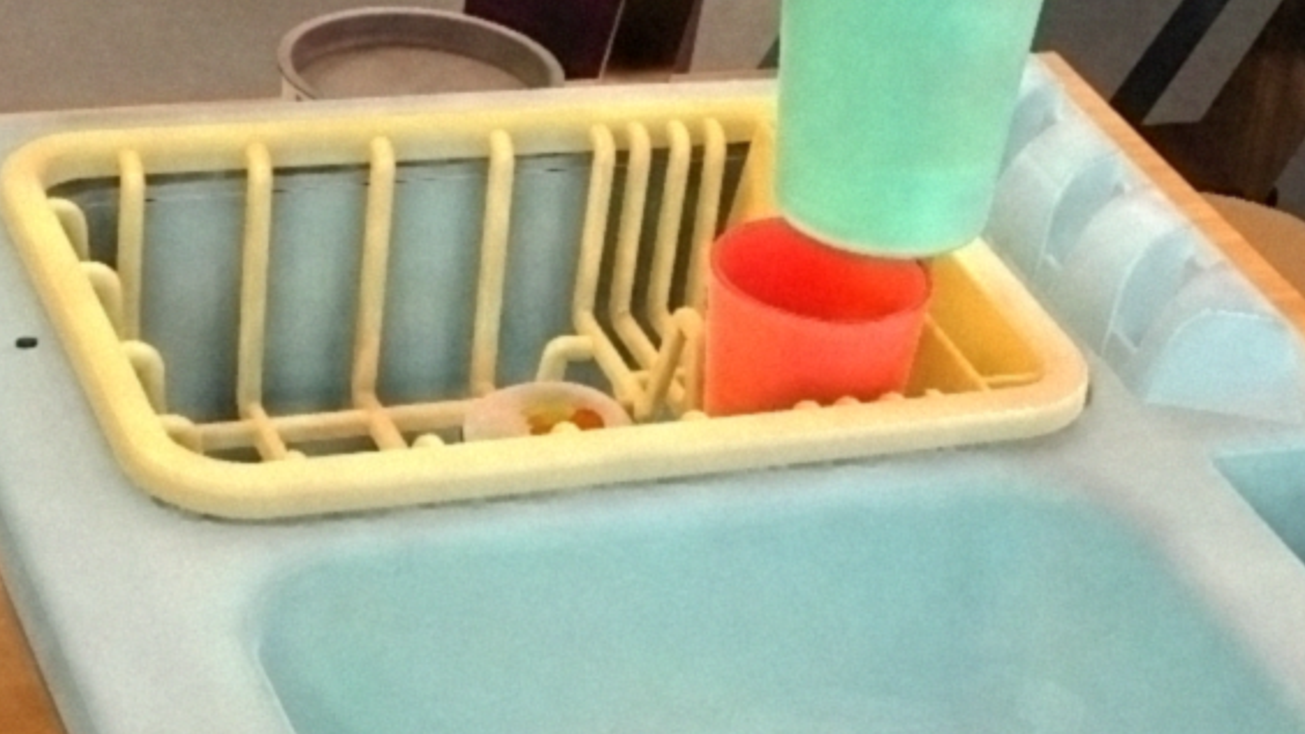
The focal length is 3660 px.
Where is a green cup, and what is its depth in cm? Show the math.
Pixel: (880, 174)
Endpoints: (782, 24), (1031, 38)
Size in the image = sqrt((1031 - 782)^2 + (38 - 24)^2) = 249 px
Actual size: about 4.3 cm
Distance from the camera = focal length * actual size / size in the image = 3660 * 4.3 / 249 = 63.2 cm
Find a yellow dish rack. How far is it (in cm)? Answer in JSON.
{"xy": [961, 369], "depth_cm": 69.7}
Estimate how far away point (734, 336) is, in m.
0.684
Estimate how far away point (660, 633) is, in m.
0.657
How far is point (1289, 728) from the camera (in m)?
0.628
